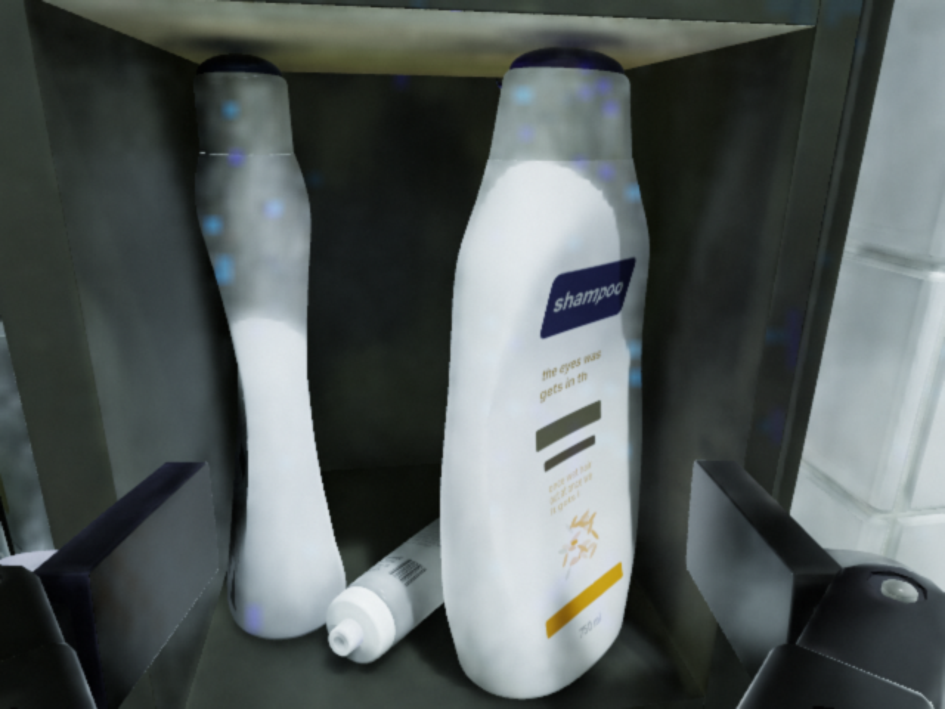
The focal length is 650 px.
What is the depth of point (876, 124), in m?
0.182
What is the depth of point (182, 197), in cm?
26.1
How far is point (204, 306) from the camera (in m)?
0.289
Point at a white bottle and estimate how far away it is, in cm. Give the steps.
Pixel: (552, 522)
Edge pixels: (529, 698), (563, 47)
Apparent size = √((563 - 529)² + (698 - 47)²) = 652 px
Real size ≈ 21.9 cm
Depth = focal length × real size / apparent size = 650 × 21.9 / 652 = 21.8 cm
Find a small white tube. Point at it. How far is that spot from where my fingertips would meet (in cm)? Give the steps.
Where the fingertips would meet: at (451, 484), depth ≈ 13.0 cm
Small white tube: at (406, 569), depth ≈ 27.2 cm
Ahead = object depth - fingertip depth = 27.2 - 13.0 = 14.2 cm
Right of the fingertips ≈ -2.3 cm
Down from the fingertips ≈ 6.4 cm
Straight-line distance = √(ahead² + right² + down²) = √(14.2² + (-2.3)² + 6.4²) = 15.7 cm
